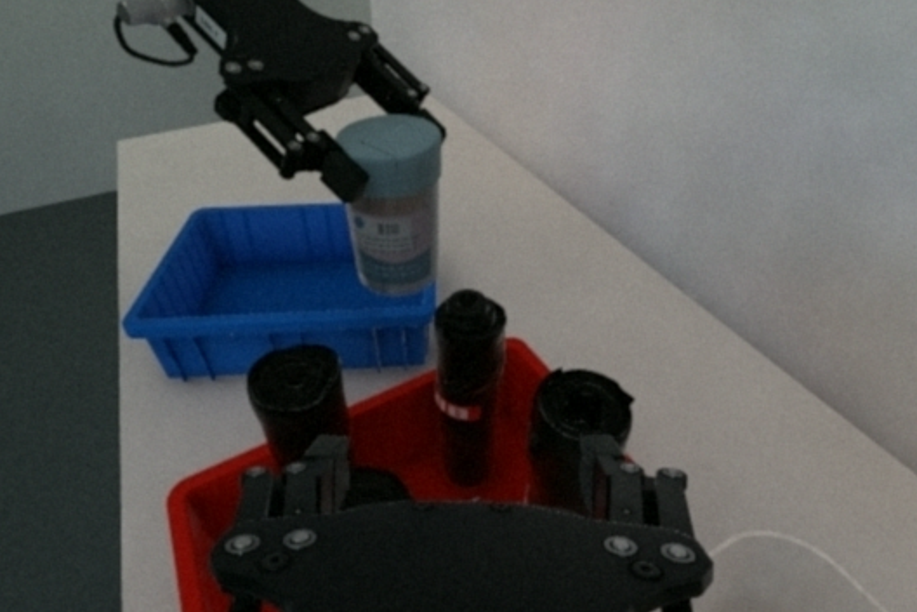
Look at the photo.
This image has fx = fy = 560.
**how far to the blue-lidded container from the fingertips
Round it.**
about 12 cm

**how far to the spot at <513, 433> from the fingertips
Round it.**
about 27 cm

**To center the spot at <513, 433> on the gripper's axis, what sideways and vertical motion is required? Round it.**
right 3 cm and down 8 cm

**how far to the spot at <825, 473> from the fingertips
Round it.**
about 36 cm

